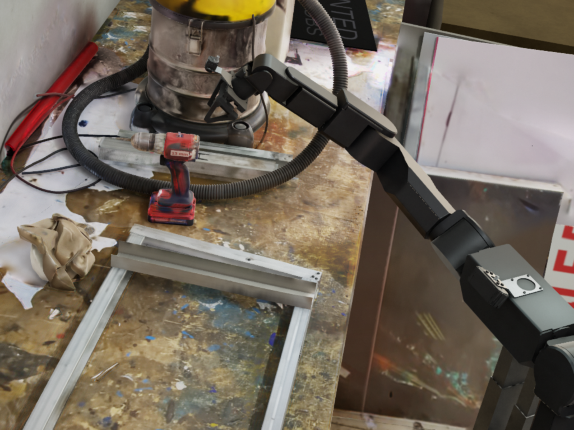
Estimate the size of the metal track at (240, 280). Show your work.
True span ≈ 44.6 cm
Opposite edges: (117, 254), (313, 296)
Span in the image = √((313 − 117)² + (296 − 254)²) = 200 px
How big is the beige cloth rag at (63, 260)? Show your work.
True span ≈ 17.7 cm
Opposite edges: (47, 217), (75, 289)
Span in the image = √((75 − 47)² + (289 − 217)²) = 77 px
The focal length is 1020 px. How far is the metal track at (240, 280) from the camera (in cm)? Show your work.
Distance from the camera = focal length × true span ÷ span in the image = 1020 × 44.6 ÷ 200 = 227.5 cm
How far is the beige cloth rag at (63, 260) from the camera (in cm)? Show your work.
Distance from the camera = focal length × true span ÷ span in the image = 1020 × 17.7 ÷ 77 = 234.5 cm
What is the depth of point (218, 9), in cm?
246.1
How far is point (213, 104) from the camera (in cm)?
233.1
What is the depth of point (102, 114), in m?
2.81
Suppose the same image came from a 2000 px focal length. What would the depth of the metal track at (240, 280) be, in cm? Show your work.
Distance from the camera = focal length × true span ÷ span in the image = 2000 × 44.6 ÷ 200 = 446.0 cm
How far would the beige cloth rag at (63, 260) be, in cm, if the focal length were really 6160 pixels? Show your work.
Distance from the camera = focal length × true span ÷ span in the image = 6160 × 17.7 ÷ 77 = 1416.0 cm
